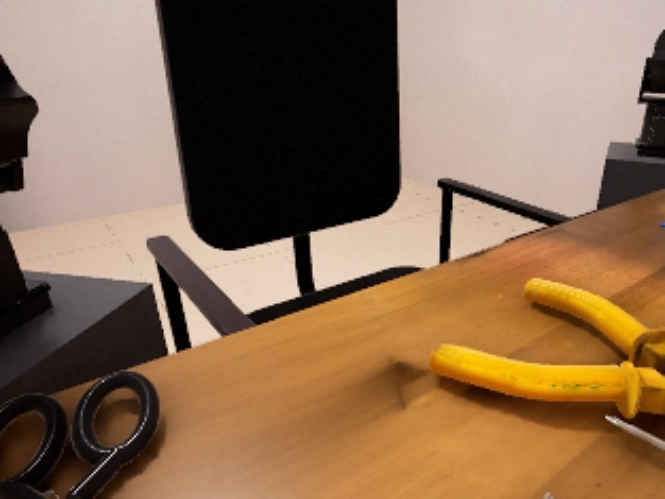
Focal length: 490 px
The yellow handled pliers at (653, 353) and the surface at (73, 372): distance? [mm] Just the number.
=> 308
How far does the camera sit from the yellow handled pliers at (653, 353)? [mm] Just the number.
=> 211
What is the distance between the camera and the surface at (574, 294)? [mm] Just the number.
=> 267
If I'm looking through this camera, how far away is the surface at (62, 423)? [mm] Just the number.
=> 217
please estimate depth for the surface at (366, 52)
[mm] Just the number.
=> 833
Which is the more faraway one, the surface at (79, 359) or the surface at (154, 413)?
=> surface at (79, 359)
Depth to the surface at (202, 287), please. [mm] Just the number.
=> 570
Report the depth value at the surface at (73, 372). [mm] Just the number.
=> 302
